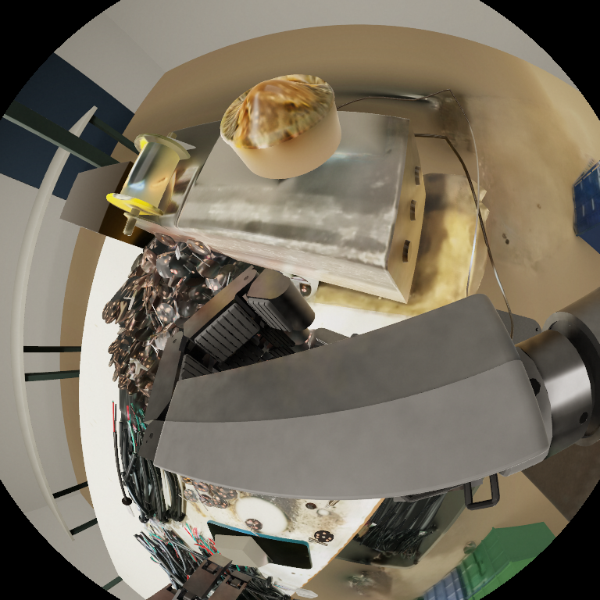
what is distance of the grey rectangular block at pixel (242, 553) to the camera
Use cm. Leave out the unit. 19.2
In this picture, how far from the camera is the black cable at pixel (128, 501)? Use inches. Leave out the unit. 10.8
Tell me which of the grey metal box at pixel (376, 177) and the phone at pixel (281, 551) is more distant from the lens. phone
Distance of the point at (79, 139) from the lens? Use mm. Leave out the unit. 209
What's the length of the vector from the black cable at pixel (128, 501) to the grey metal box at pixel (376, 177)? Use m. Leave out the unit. 0.634
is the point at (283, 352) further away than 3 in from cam yes
